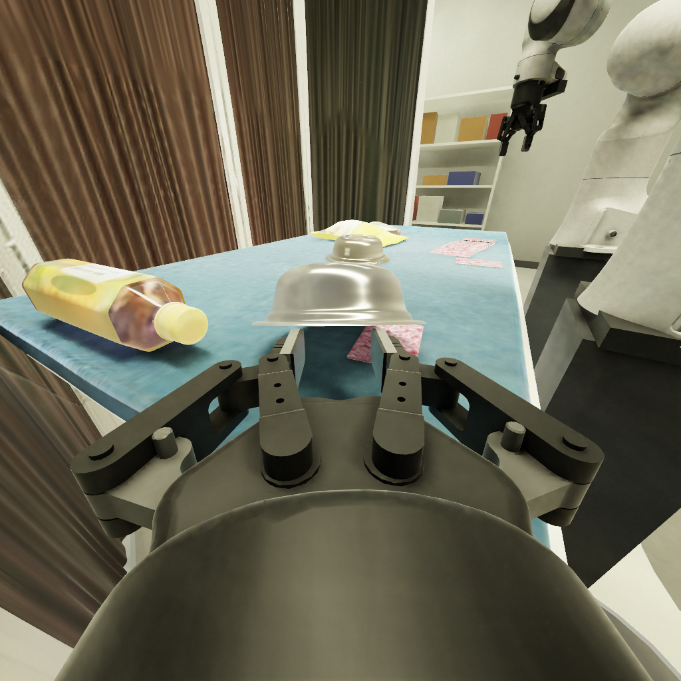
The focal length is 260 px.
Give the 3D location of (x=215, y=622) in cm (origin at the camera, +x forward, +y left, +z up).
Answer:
(2.1, 1.0, -2.2)

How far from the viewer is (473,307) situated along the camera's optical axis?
0.325m

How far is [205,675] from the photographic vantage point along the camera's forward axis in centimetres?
1.8

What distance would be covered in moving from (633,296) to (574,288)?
494mm

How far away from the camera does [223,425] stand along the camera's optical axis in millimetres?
104

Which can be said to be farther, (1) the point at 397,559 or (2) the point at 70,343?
(2) the point at 70,343

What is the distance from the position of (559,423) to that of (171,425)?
0.376 ft

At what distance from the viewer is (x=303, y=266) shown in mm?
178

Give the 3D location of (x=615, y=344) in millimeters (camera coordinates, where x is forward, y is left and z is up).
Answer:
(238, -249, -3)

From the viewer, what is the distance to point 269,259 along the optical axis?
0.548 metres

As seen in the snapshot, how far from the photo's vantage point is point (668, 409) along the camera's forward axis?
249mm

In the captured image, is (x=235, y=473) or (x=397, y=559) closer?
(x=397, y=559)

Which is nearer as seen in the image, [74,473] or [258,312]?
[74,473]

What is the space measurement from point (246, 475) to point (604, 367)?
0.348 metres

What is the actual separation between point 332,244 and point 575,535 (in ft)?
2.373

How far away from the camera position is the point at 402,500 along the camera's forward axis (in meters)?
0.029

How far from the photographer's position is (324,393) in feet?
0.603
